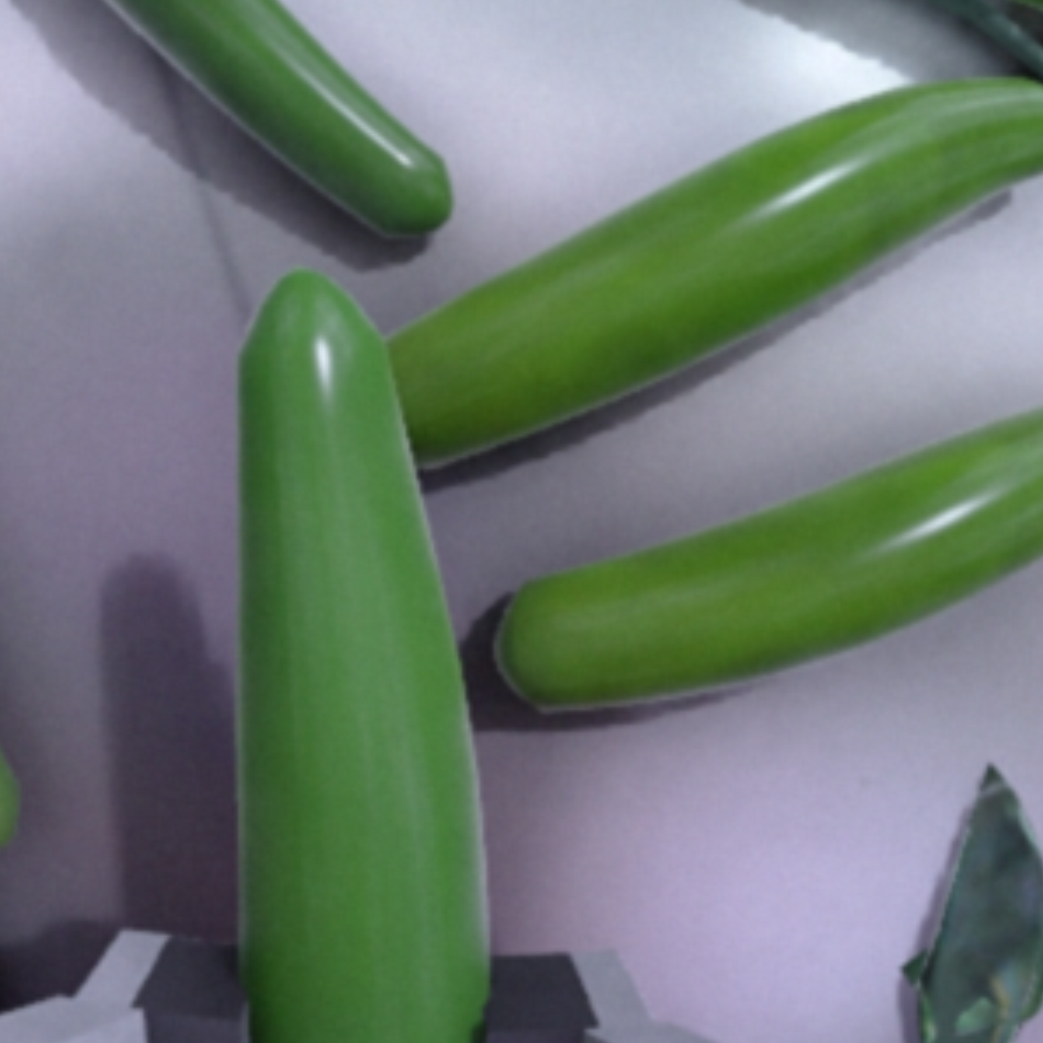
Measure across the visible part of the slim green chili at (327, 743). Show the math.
Physical size ≈ 1.8 cm
Edges: (238, 744), (471, 743)
Apparent size = √((471 − 238)² + (744 − 743)²) = 233 px
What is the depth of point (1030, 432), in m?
0.094
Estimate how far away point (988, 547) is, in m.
0.089
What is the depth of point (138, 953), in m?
0.069
